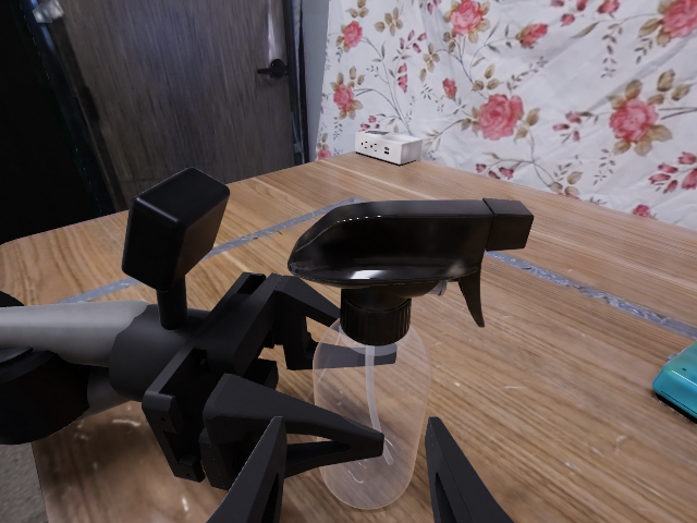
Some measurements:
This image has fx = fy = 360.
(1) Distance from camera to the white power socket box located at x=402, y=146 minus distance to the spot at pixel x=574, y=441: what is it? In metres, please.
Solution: 0.498
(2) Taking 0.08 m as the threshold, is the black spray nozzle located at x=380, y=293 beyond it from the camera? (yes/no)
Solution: yes
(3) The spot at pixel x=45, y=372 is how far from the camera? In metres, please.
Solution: 0.183
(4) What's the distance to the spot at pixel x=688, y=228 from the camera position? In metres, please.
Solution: 0.531
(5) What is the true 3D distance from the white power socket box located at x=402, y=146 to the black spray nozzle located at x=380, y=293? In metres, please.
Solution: 0.665
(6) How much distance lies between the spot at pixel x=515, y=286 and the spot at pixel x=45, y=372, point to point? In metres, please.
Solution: 0.408
